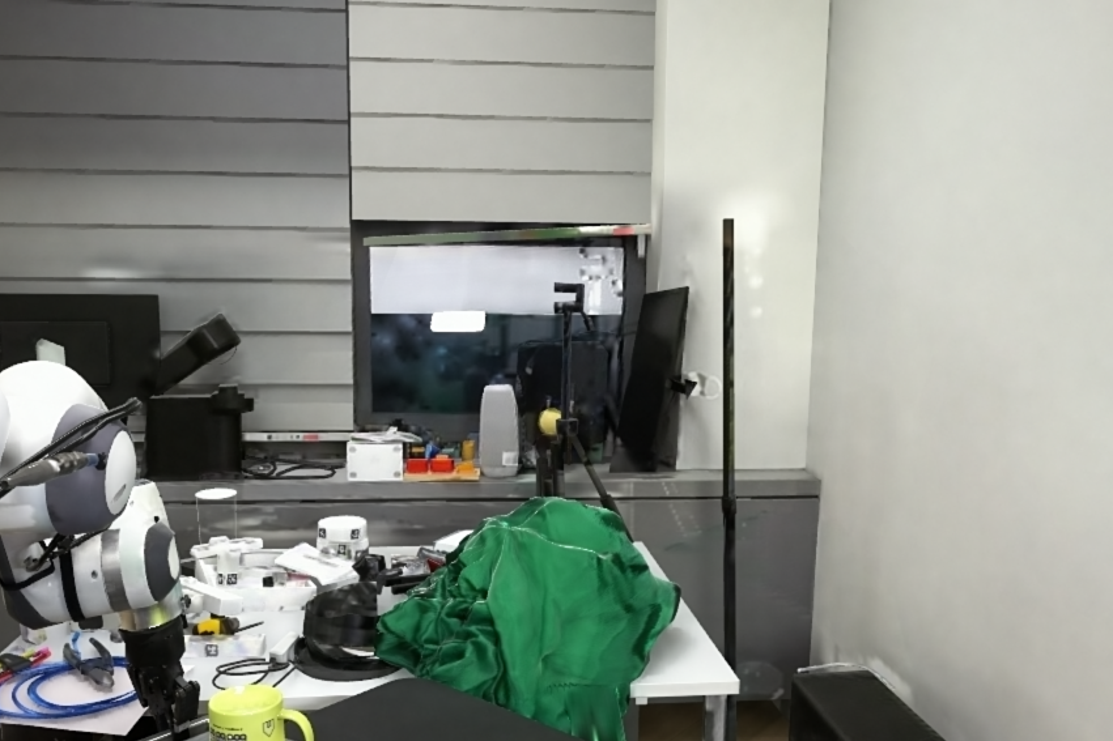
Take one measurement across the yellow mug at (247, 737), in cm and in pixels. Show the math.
True size ≈ 11.8 cm
Edges: (209, 739), (313, 735)
Size in pixels = √((313 − 209)² + (739 − 735)²) = 104 px
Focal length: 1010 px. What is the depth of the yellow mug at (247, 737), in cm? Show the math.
Depth = focal length × true size ÷ size in pixels = 1010 × 11.8 ÷ 104 = 114.6 cm
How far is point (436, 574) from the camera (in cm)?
180.1
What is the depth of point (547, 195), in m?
2.92
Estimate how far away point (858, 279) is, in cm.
259.4
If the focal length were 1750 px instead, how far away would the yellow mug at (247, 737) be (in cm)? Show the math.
Depth = focal length × true size ÷ size in pixels = 1750 × 11.8 ÷ 104 = 198.6 cm
